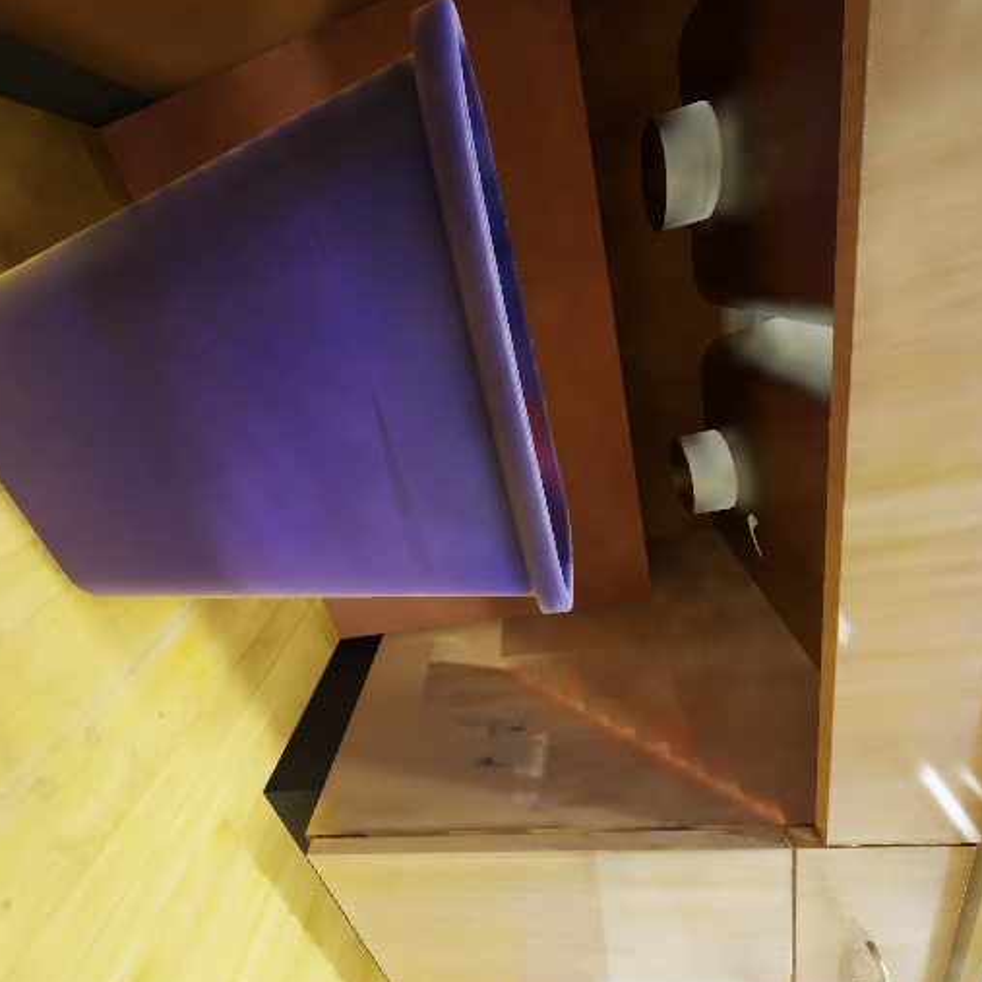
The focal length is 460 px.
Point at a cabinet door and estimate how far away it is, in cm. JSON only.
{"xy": [582, 936], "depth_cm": 58.0}
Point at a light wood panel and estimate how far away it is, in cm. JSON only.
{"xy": [864, 897], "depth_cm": 48.0}
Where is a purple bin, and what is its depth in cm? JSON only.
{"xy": [152, 401], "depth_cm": 34.0}
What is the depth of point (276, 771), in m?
0.703
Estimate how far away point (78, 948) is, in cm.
42.8
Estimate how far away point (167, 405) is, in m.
0.337
